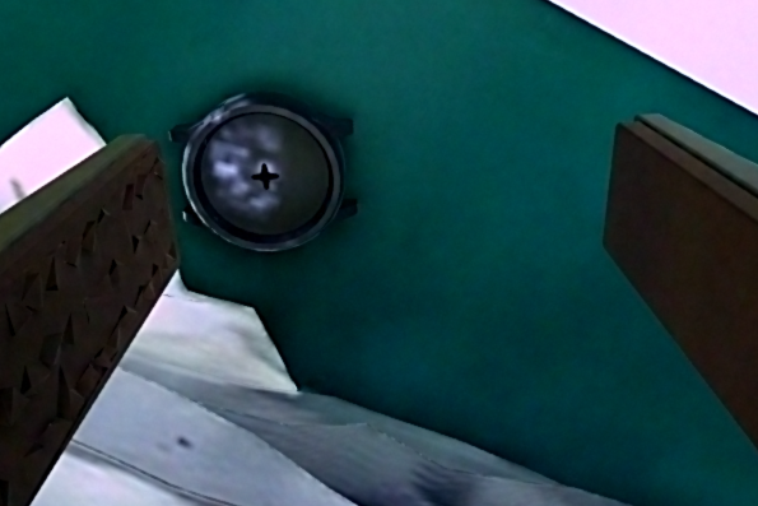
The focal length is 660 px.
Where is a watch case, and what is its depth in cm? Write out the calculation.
Pixel: (232, 207)
Edges: (183, 174), (345, 167)
Size in pixels = √((345 − 183)² + (174 − 167)²) = 162 px
Physical size ≈ 4.8 cm
Distance = focal length × physical size ÷ size in pixels = 660 × 4.8 ÷ 162 = 19.6 cm
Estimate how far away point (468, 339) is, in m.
0.239
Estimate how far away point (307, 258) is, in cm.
22.1
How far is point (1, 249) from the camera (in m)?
0.057
